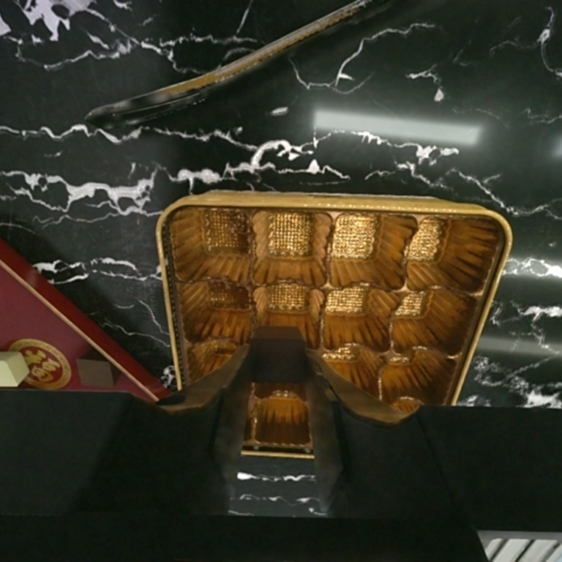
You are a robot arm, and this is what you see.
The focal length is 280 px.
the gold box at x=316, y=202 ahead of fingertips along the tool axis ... 44 mm
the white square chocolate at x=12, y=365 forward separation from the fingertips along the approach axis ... 41 mm
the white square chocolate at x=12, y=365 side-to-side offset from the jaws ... Left: 229 mm
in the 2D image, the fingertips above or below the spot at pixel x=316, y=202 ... Below
